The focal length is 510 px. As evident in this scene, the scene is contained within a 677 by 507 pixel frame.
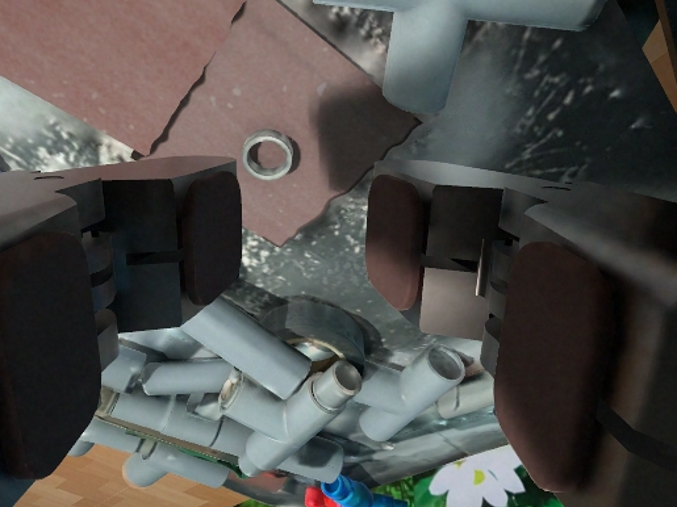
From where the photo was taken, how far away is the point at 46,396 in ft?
0.20

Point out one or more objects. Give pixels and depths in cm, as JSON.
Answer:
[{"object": "grey tee pipe fitting", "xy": [271, 444], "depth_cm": 30.1}, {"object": "blue plastic water tap", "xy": [321, 499], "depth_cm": 42.5}]

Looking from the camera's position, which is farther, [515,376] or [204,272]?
[204,272]

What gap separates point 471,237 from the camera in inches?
4.20

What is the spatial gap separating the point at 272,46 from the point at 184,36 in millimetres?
31

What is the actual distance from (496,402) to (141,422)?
0.29 m

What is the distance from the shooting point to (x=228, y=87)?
196 mm

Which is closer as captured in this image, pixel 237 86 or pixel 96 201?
pixel 96 201

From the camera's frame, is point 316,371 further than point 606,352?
Yes

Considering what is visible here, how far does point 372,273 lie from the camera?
0.14 m

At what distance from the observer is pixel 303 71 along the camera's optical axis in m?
0.19

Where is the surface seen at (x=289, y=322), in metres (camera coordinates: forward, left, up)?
(0.269, 0.026, -0.037)

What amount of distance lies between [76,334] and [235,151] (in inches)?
6.13

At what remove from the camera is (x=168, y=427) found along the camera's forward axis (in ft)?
1.06

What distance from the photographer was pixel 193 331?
0.25 m

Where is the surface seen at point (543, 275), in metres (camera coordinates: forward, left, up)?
(0.066, -0.026, -0.003)

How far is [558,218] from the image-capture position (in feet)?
0.23

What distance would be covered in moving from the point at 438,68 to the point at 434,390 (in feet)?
0.62
